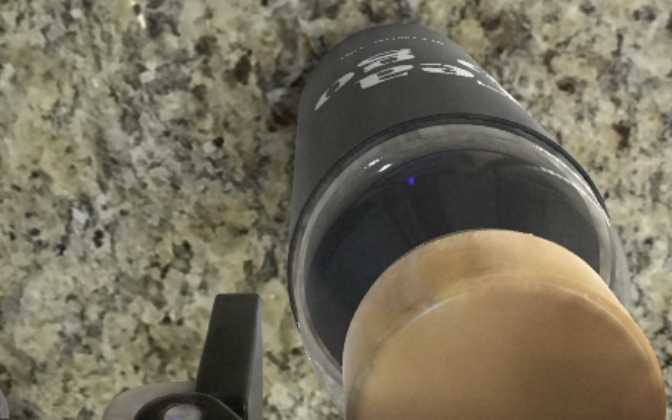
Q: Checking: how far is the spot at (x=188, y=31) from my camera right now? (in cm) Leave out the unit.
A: 35.8
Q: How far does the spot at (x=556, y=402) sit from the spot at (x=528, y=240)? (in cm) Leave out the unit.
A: 2.7
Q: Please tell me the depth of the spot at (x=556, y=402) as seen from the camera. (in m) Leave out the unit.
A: 0.149
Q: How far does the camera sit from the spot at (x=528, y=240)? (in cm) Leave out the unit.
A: 16.1
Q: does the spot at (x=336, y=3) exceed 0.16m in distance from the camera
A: Yes
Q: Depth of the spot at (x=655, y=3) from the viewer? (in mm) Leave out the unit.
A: 360
